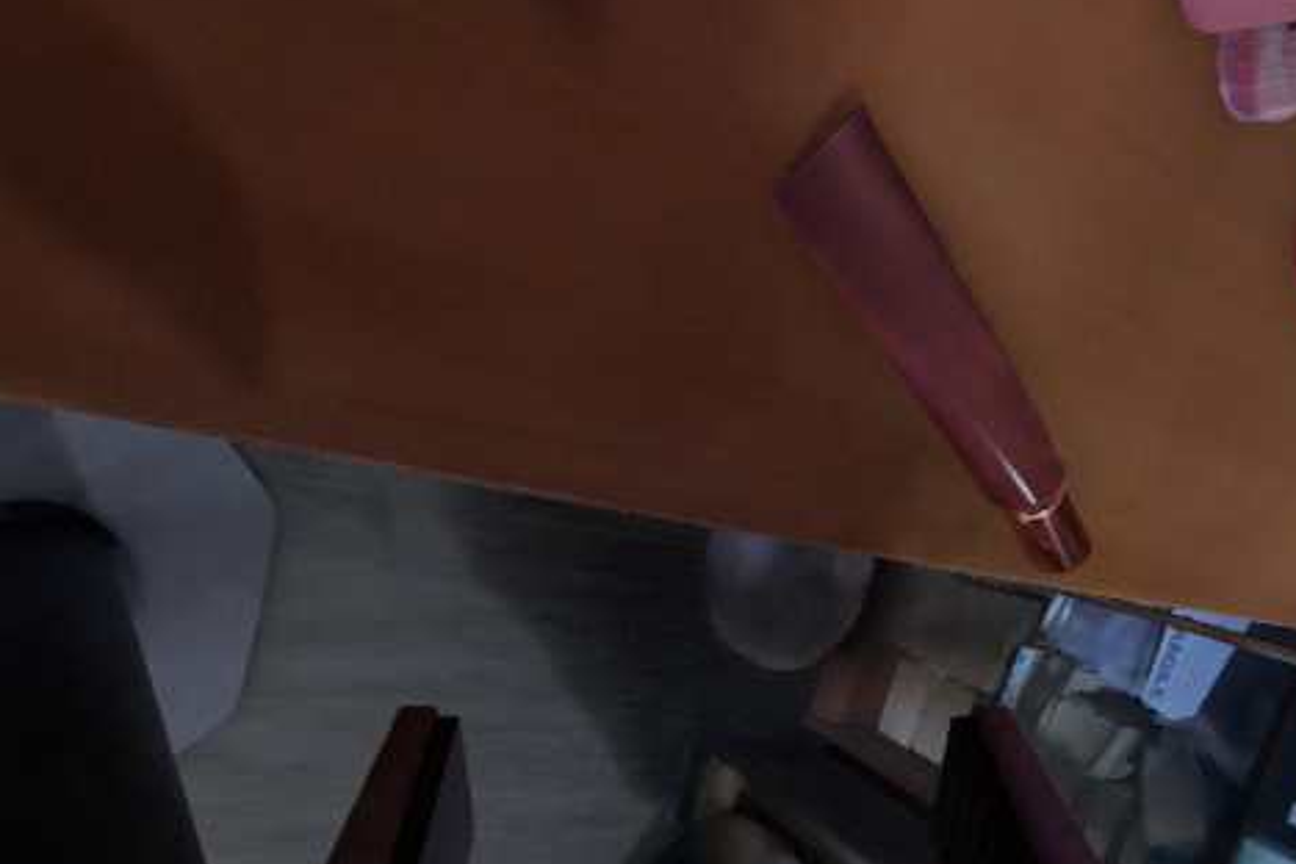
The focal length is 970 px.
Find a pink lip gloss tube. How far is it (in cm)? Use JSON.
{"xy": [876, 270], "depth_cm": 19.0}
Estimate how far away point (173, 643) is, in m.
1.195
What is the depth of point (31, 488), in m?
1.069
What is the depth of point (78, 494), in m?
1.095
